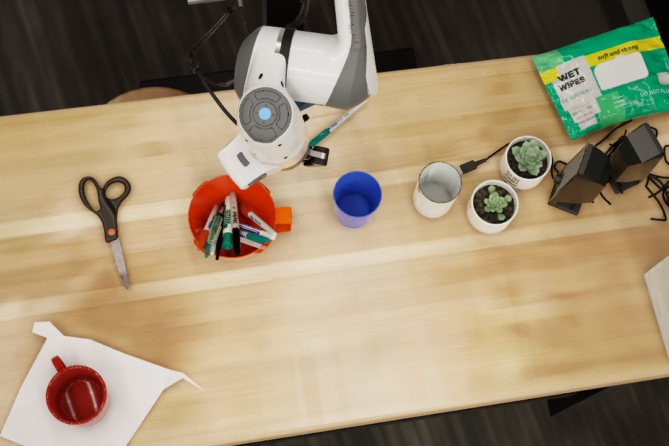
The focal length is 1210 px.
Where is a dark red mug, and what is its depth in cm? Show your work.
Pixel: (65, 400)
Edges: (48, 384), (108, 407)
Size in pixels = √((108 - 48)² + (407 - 384)²) = 64 px
Actual size ≈ 10.1 cm
Distance = focal length · actual size / size in pixels = 1210 · 10.1 / 64 = 191.0 cm
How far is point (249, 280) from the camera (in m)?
1.956
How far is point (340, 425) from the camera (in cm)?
191.2
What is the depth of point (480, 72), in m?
2.097
